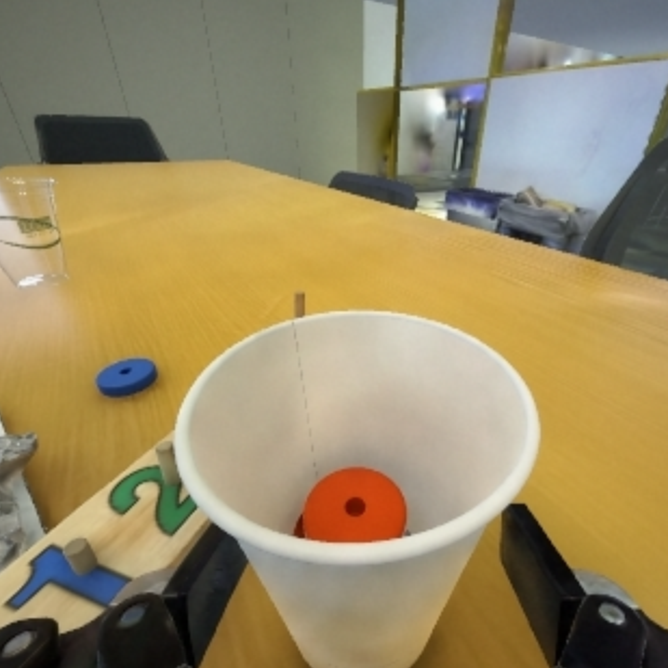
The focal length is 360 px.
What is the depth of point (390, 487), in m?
0.138
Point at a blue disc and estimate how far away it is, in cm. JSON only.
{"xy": [135, 379], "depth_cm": 25.5}
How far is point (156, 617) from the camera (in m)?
0.074
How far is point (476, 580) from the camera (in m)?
0.155
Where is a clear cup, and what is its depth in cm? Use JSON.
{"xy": [20, 230], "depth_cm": 37.7}
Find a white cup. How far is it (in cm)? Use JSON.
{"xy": [381, 610], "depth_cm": 8.0}
